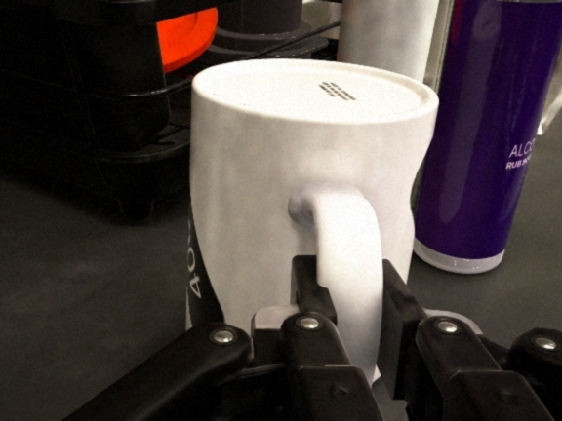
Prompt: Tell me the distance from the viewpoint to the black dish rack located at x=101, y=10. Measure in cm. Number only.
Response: 23.5

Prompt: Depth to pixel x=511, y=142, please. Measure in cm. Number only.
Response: 26.2

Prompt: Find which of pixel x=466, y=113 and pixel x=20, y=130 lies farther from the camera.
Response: pixel x=20, y=130

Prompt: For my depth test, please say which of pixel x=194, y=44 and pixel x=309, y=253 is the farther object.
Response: pixel x=194, y=44

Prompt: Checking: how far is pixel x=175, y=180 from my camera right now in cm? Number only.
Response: 31.8

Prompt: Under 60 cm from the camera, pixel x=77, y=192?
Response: Yes

